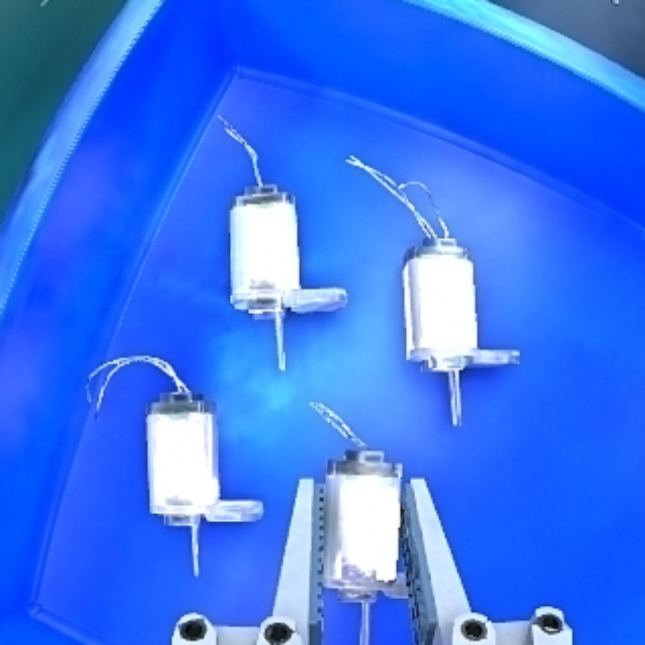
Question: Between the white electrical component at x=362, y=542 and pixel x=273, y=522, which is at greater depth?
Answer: pixel x=273, y=522

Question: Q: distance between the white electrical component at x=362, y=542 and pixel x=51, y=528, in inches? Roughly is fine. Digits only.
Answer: 5

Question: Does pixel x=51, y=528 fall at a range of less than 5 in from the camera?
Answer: no

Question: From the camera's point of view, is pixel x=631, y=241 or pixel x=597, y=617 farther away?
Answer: pixel x=631, y=241

